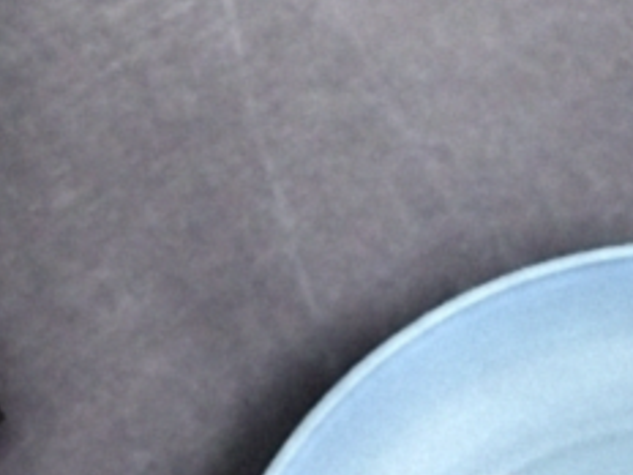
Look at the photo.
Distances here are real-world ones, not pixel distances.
straight-line distance pixel (99, 170) to pixel (50, 173): 0.4 inches.
range to pixel (50, 173): 10.6 inches.
pixel (107, 156) depth estimate: 10.7 inches.
camera depth of pixel (181, 105): 11.0 inches.
3D dist pixel (181, 105) to pixel (55, 247): 1.8 inches.
